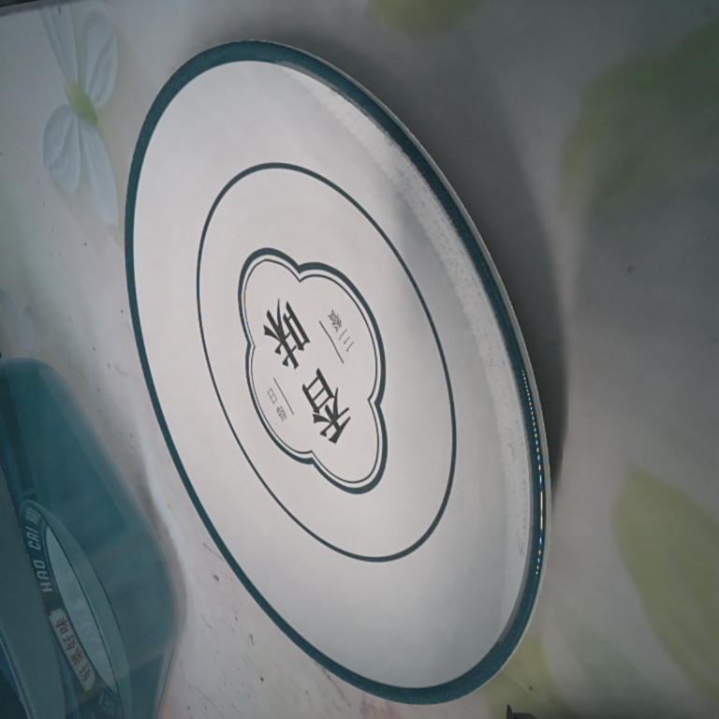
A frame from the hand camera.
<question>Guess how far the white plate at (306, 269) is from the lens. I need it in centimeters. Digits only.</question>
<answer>19.0</answer>
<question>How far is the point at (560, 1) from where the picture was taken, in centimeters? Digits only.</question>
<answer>12.1</answer>
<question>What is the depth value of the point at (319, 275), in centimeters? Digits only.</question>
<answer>18.6</answer>
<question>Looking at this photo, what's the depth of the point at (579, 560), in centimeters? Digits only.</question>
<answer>15.3</answer>
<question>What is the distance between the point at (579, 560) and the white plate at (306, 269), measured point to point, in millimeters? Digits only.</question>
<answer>99</answer>
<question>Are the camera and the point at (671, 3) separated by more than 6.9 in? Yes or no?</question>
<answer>no</answer>
